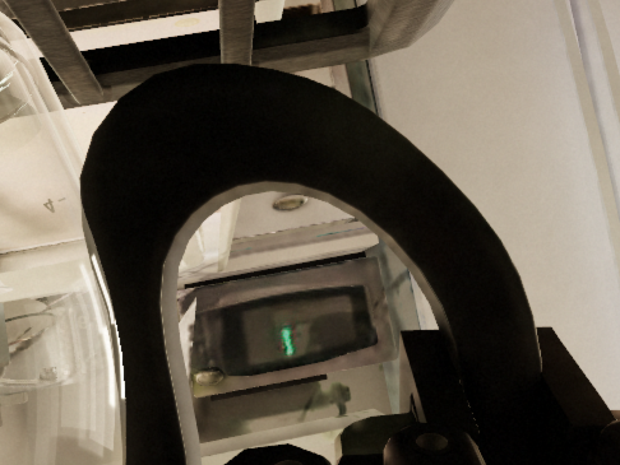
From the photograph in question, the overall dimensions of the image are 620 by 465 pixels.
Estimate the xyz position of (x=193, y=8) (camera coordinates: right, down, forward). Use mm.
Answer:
(-44, -85, 370)

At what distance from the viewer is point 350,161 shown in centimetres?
14.9

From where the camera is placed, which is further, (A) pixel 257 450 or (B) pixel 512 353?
(B) pixel 512 353

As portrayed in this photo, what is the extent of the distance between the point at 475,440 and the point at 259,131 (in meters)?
0.06

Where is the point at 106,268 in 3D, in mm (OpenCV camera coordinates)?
(-31, 5, 148)

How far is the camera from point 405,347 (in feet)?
0.52

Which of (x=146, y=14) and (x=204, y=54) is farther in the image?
(x=146, y=14)

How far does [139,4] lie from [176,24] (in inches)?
0.71

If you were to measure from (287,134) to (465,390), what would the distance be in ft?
0.16

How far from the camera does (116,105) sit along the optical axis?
150mm

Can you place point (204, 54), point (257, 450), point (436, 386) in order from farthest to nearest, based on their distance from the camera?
point (204, 54), point (436, 386), point (257, 450)

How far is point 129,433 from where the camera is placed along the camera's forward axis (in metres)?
0.15

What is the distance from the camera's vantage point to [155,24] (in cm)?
37.5

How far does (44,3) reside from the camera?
9.15 inches

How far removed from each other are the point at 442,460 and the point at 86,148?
0.49 meters

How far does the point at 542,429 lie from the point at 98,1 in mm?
243

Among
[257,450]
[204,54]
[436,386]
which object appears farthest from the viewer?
[204,54]

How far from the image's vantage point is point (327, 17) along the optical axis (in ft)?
1.07

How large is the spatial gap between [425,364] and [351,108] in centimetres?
4.1

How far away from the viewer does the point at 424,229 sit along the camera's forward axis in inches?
5.83

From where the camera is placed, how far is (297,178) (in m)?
0.15

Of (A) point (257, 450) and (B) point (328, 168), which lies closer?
(A) point (257, 450)

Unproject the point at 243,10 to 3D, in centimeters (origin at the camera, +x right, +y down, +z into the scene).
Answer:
(-1.8, -6.1, 26.7)
